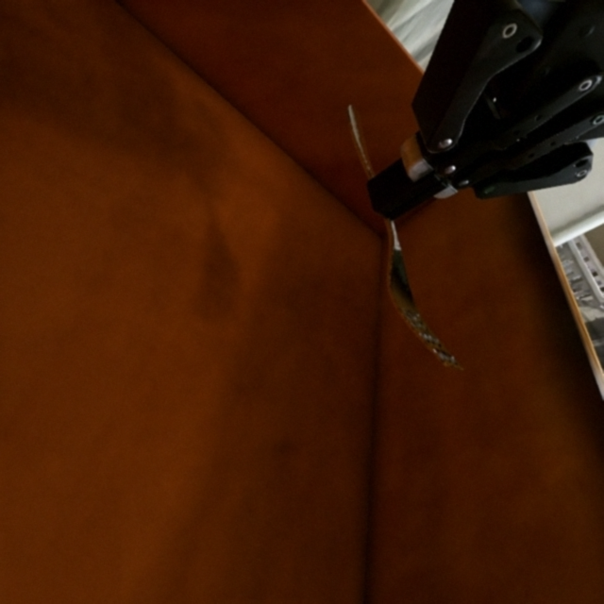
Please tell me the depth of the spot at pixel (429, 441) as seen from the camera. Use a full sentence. Along the camera's viewing axis, the spot at pixel (429, 441) is 0.229 m out.
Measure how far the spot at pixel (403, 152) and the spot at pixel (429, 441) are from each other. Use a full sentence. Going straight from the spot at pixel (403, 152) to the spot at pixel (429, 441) covers 0.157 m.
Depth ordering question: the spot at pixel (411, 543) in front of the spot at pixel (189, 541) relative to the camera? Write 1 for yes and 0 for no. 0
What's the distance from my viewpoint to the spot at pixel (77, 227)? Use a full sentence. The camera depth at the spot at pixel (77, 227) is 0.193 m.
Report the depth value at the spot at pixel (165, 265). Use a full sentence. The camera is separated from the spot at pixel (165, 265) by 0.217 m.
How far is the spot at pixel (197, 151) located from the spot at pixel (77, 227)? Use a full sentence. As the crow flies, the spot at pixel (197, 151) to the spot at pixel (77, 227) is 0.114 m.
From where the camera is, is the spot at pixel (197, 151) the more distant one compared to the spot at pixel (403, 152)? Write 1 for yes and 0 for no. 1
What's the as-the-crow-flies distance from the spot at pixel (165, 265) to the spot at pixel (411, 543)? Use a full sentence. The estimated distance from the spot at pixel (411, 543) to the spot at pixel (165, 265) is 0.191 m.
